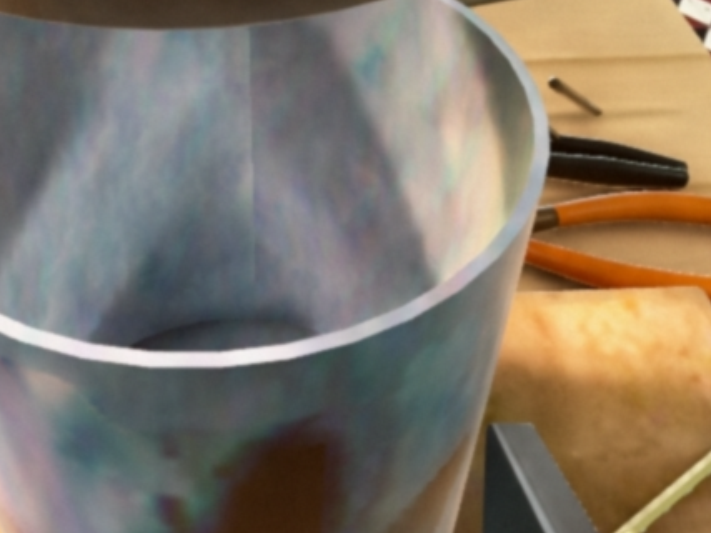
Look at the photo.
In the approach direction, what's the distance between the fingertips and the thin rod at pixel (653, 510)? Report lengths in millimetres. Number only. 33
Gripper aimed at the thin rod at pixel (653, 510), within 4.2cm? No.
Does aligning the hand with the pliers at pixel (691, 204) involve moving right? Yes.
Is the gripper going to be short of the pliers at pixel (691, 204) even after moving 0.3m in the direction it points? No.
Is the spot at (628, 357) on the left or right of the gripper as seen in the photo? right
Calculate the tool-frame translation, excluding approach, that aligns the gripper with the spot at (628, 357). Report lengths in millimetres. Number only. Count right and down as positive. (99, 15)
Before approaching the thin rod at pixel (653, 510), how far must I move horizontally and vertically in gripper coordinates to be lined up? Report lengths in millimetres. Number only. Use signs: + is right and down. (91, 34)
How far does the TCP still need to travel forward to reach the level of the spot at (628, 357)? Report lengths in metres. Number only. 0.074
